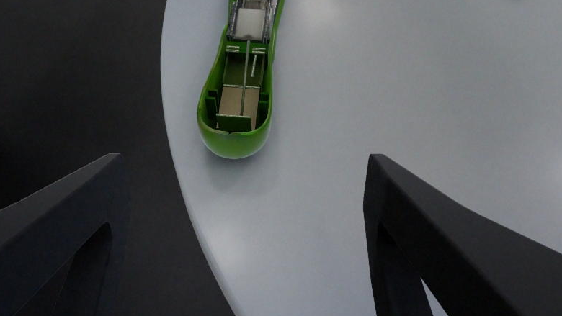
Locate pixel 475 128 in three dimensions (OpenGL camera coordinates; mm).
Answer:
(78, 12, -214)

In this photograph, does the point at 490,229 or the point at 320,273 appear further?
the point at 320,273

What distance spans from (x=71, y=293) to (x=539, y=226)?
0.161 m

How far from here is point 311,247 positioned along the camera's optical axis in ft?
0.609

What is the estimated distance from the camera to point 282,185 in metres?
0.198

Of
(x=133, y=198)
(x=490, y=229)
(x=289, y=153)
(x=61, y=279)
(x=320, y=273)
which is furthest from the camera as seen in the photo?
(x=133, y=198)

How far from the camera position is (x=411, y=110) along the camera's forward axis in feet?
0.717

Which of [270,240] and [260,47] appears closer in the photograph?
[270,240]

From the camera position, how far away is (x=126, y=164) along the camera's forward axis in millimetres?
512

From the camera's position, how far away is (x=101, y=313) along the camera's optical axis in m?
0.096

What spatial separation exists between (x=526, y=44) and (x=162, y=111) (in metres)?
0.385

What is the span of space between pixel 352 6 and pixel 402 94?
0.056 metres

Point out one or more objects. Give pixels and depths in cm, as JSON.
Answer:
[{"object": "green stapler", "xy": [248, 111], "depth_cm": 19.8}]

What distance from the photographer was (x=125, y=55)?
588 mm

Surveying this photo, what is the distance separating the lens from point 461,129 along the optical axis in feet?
0.702

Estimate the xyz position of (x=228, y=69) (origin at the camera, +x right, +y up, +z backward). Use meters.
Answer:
(-0.021, 0.035, -0.212)

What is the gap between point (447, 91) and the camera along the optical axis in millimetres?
225

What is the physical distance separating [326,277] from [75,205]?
0.370 ft
